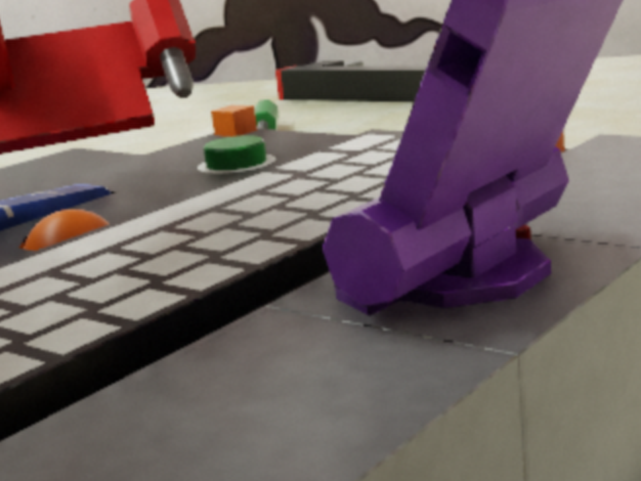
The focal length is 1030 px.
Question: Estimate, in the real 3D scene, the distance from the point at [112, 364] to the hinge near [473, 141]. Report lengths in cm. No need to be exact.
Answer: I get 6 cm.

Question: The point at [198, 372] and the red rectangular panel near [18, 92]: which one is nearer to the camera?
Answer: The point at [198, 372].

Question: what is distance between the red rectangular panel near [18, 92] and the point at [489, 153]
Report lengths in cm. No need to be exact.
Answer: Around 15 cm.

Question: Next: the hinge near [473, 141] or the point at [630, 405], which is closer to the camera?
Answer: The hinge near [473, 141] is in front.

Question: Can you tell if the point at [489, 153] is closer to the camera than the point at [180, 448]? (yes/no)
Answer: no

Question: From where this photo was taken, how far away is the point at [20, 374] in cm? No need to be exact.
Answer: Estimated at 15 cm.

